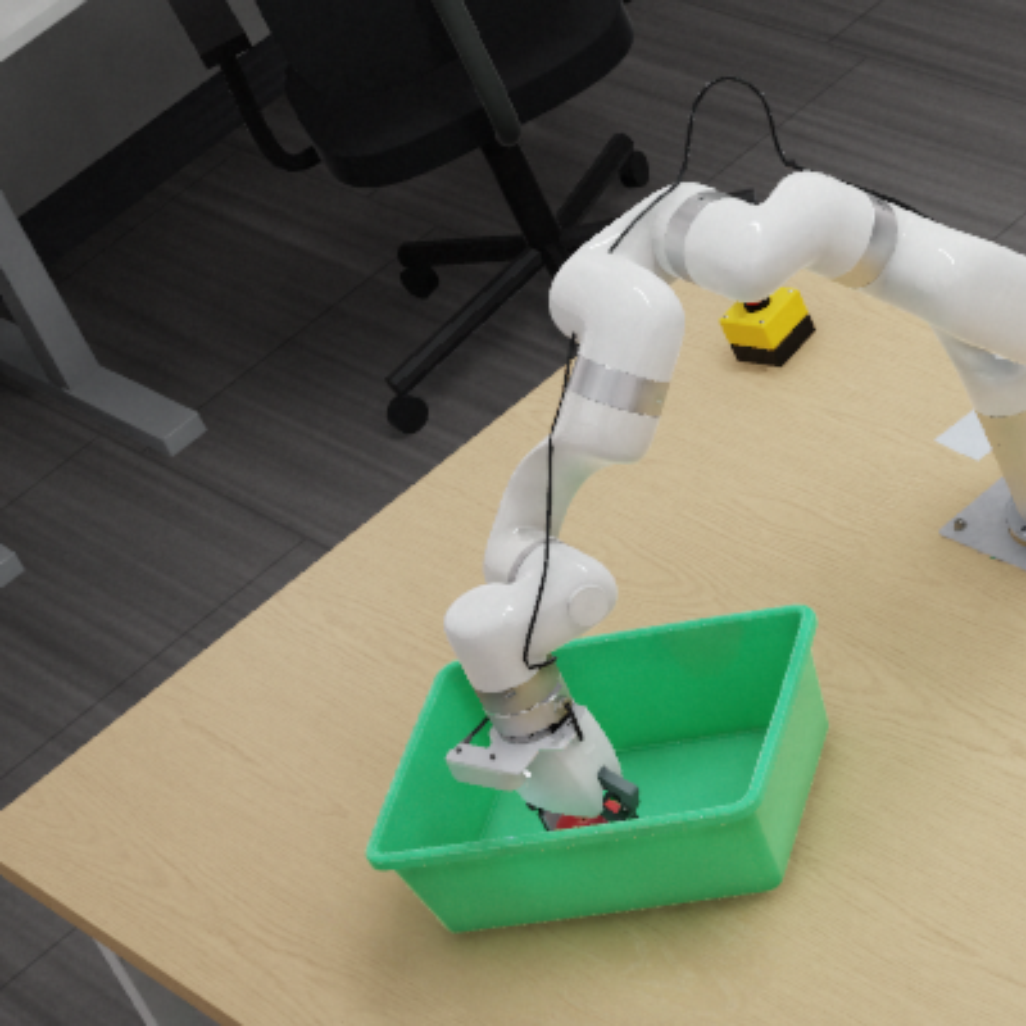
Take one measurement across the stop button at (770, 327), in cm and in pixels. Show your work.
Actual size ≈ 9.0 cm
Opposite edges: (731, 345), (807, 312)
Apparent size = sqrt((807 - 731)^2 + (345 - 312)^2) = 83 px
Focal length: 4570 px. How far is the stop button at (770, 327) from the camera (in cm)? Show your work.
Distance from the camera = focal length * actual size / apparent size = 4570 * 9.0 / 83 = 495.5 cm
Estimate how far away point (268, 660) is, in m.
4.869
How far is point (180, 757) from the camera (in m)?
4.782
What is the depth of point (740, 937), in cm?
420.9
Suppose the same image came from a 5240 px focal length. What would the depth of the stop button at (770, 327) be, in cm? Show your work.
Distance from the camera = focal length * actual size / apparent size = 5240 * 9.0 / 83 = 568.2 cm
